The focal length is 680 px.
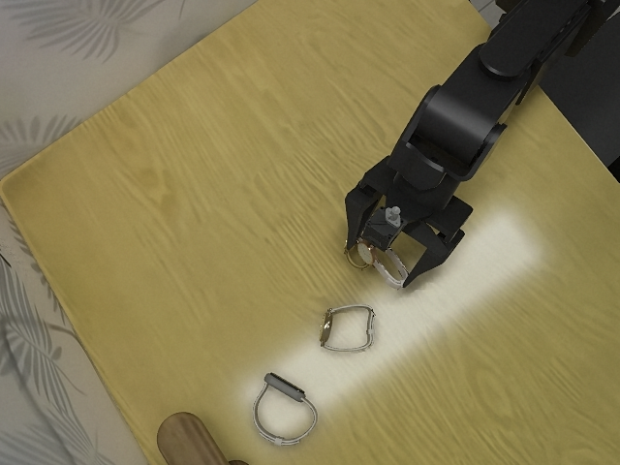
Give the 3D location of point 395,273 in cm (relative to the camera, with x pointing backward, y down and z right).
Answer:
(-76.6, 4.6, 9.7)

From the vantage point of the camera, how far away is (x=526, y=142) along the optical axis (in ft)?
2.57

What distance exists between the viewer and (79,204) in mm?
818

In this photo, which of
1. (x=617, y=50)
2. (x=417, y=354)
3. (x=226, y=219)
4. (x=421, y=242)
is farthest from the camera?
(x=617, y=50)

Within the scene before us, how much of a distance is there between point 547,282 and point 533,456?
0.611 feet

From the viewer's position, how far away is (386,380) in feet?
2.43

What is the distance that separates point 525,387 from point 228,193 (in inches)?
15.68

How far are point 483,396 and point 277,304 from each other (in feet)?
0.81

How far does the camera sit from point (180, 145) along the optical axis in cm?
82.2

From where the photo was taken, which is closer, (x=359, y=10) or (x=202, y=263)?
(x=202, y=263)

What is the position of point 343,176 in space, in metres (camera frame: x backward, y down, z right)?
(-0.795, -0.065, 0.039)

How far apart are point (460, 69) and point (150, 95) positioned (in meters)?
0.41

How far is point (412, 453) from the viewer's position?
72.3cm

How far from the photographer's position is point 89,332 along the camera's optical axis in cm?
78.3

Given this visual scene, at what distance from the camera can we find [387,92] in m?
0.81

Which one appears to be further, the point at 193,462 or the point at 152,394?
the point at 152,394

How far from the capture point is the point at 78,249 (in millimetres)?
806
